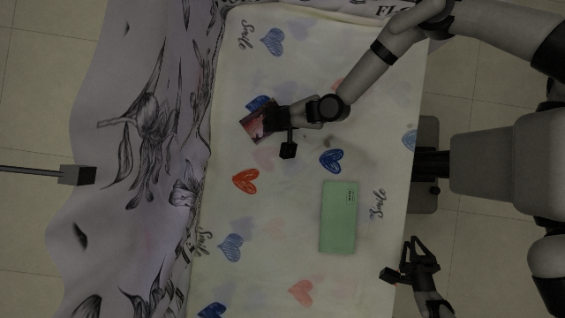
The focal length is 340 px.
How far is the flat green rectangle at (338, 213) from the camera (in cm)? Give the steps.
True size ≈ 21.4 cm
Endpoints: (336, 253), (341, 182)
Apparent size = √((341 − 336)² + (253 − 182)²) = 71 px
Depth = focal length × true size / apparent size = 340 × 21.4 / 71 = 102.5 cm
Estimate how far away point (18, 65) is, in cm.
171.3
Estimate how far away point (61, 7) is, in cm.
172.7
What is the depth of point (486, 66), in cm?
183.2
